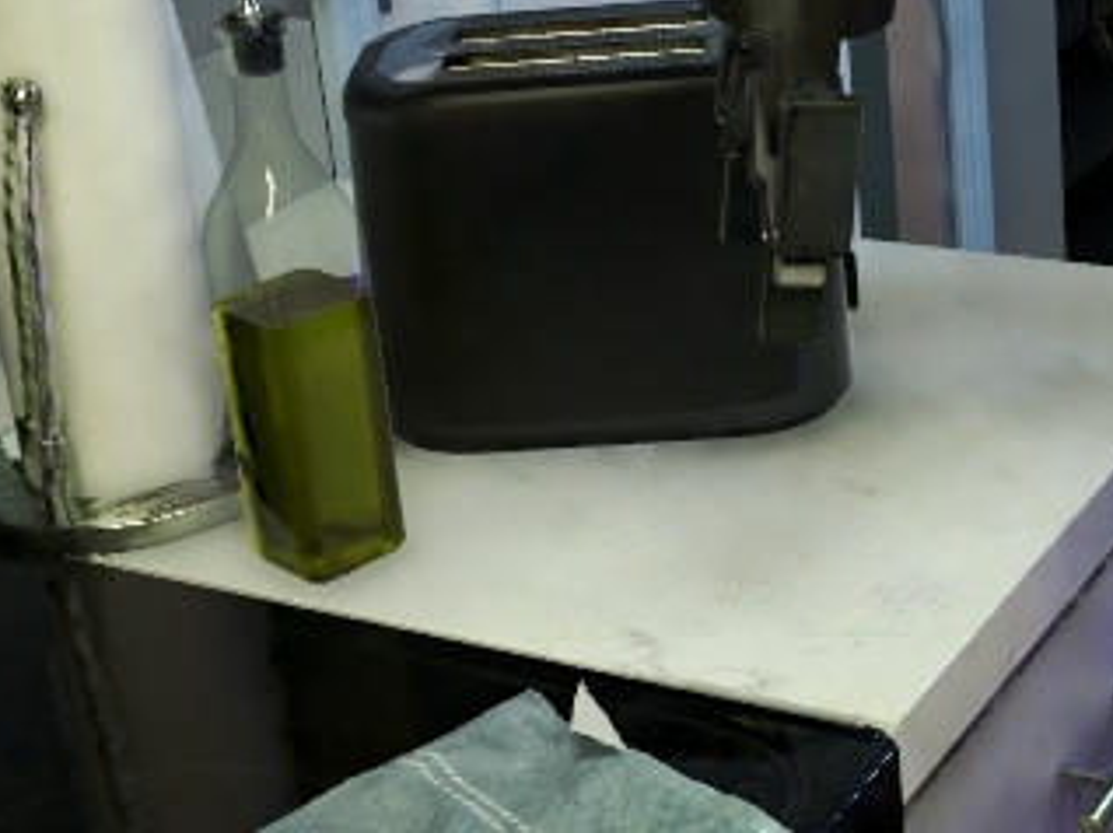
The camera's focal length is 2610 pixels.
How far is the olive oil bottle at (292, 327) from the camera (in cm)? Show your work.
Real span ≈ 7.2 cm
Endpoints: (217, 340), (374, 315)
Apparent span = √((374 - 217)² + (340 - 315)²) = 159 px
Distance = focal length × real span / apparent span = 2610 × 7.2 / 159 = 118.2 cm
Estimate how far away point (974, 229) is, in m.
2.694
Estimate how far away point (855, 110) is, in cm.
91.4
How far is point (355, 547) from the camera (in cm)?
119.3
